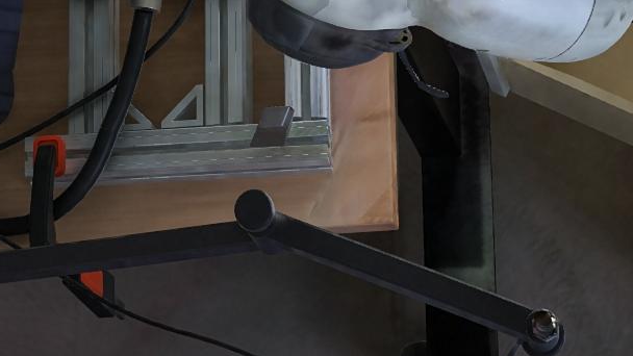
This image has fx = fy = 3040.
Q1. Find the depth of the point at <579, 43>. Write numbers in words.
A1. two hundred twenty-one centimetres

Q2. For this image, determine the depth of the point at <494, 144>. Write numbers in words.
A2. three hundred fifty-one centimetres

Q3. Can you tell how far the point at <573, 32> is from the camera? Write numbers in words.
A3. two hundred nineteen centimetres

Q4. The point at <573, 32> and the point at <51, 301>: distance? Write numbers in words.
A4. one hundred forty-eight centimetres

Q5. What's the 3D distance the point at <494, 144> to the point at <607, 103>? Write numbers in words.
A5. sixty-six centimetres

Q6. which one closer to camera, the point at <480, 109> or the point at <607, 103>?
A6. the point at <607, 103>

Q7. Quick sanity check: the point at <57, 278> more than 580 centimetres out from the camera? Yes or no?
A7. no

